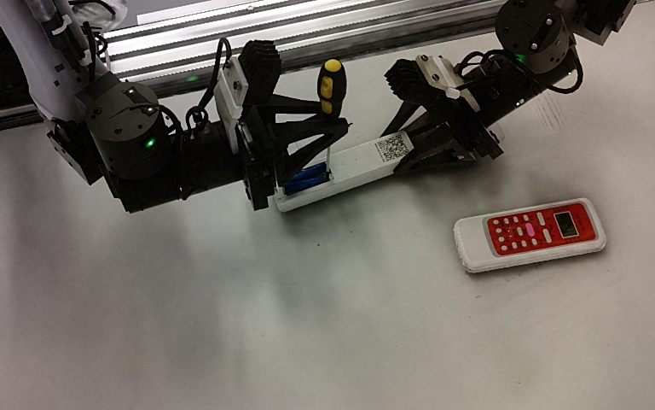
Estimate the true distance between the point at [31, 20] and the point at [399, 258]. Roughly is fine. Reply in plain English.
That's roughly 15 inches.
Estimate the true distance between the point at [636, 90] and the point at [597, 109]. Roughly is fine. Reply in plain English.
That's roughly 2 inches.
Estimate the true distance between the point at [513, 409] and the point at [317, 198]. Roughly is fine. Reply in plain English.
That's roughly 11 inches.
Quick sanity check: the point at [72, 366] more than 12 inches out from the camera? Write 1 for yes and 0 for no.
1
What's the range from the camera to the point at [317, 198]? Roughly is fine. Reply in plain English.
Close to 31 inches.
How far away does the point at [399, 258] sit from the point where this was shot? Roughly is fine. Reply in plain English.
Its depth is about 29 inches.
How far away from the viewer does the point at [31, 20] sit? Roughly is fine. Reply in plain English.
Somewhere near 23 inches.
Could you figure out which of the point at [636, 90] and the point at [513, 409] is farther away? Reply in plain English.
It would be the point at [636, 90].
